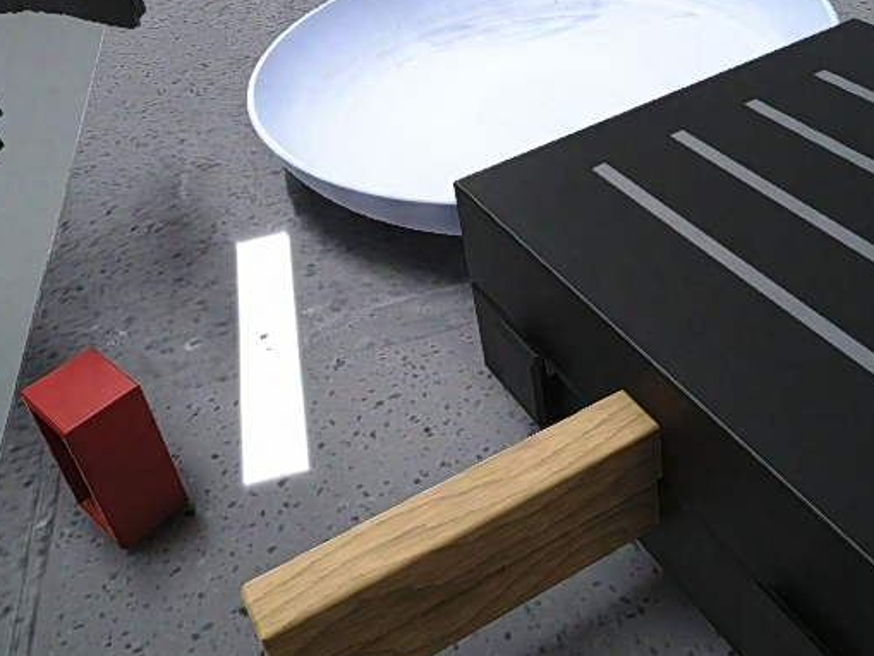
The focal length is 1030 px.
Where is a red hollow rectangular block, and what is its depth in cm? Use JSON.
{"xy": [133, 497], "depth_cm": 25.1}
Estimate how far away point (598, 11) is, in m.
0.47
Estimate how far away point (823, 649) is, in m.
0.17
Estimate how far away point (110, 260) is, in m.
0.36
